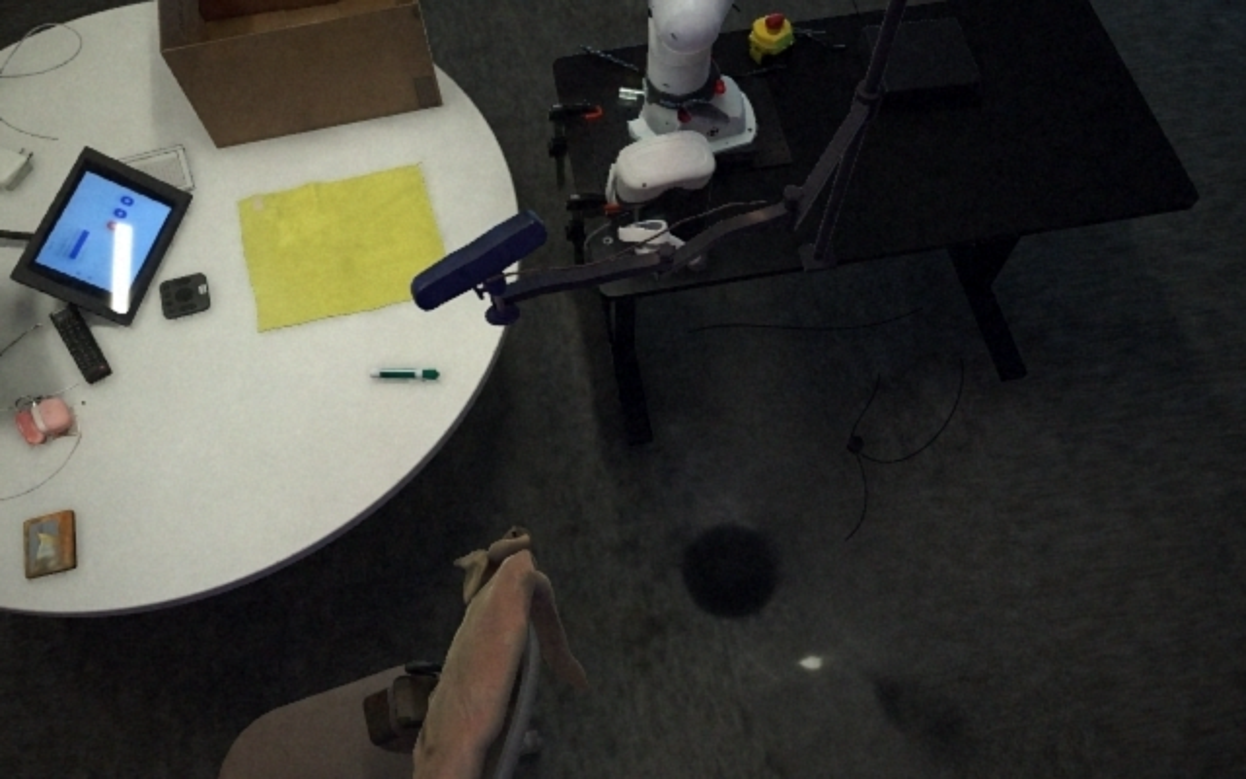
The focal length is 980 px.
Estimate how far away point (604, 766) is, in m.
2.13
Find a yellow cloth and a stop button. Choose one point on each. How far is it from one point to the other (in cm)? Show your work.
Yellow cloth: at (312, 275), depth ~ 183.6 cm
Stop button: at (777, 34), depth ~ 197.4 cm
Offset across the image ~ 102.5 cm
Depth offset = 197.4 - 183.6 = 13.8 cm
Total distance = sqrt(offset across the image**2 + depth offset**2) = sqrt(102.5**2 + 13.8**2) = 103.4 cm
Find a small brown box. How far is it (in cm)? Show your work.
Location: (55, 528)
Edges: (48, 514), (51, 574)
Span in the image = sqrt((51 - 48)**2 + (574 - 514)**2) = 60 px
True span ~ 10.2 cm
Depth = focal length * true span / span in the image = 980 * 10.2 / 60 = 166.6 cm
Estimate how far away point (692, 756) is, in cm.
213.7
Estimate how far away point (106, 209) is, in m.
1.82
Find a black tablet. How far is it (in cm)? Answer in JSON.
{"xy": [94, 238], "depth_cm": 179.7}
